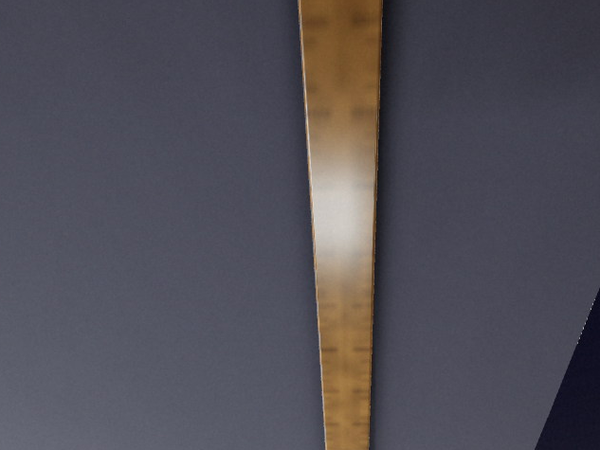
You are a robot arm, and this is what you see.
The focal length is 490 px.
Estimate the camera's range to the long wooden ruler at pixel (331, 39). [metres] ~0.152 m
How much further from the lens than the spot at pixel (222, 191) is the spot at pixel (104, 321)? [metres] ~0.033 m
What's the camera's distance to the spot at pixel (83, 434)? [metres] ~0.257 m
Please tell me whether the spot at pixel (154, 248) or the spot at pixel (479, 101) is farther from the camera. The spot at pixel (154, 248)
Let me know the depth of the spot at pixel (408, 289). [metres] ~0.198 m
Distance of the spot at pixel (145, 405) from the lens? [metres] ~0.242 m
If you measured straight from the spot at pixel (479, 101) to the long wooden ruler at pixel (331, 39) with a ruler, what would you get? [metres] ~0.050 m
